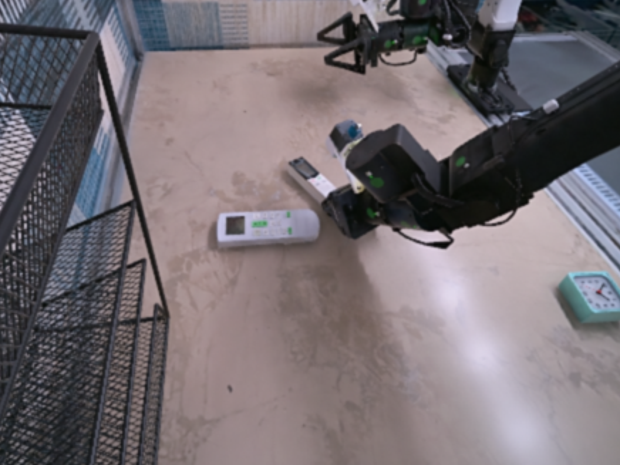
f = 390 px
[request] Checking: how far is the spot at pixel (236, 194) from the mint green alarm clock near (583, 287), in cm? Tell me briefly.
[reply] Just about 50.4 centimetres.
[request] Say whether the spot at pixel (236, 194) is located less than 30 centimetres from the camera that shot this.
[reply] No
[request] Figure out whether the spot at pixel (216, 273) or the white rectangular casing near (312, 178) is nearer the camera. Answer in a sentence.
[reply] Pretty sure it's the spot at pixel (216, 273).
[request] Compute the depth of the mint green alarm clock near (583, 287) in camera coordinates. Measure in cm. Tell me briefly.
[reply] 51.8 centimetres.
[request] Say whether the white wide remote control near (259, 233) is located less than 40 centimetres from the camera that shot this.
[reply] No
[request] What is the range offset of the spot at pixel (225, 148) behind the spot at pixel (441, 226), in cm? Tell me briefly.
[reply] By about 24.8 centimetres.
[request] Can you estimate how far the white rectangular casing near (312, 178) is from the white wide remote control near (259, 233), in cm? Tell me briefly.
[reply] Roughly 13.7 centimetres in a straight line.
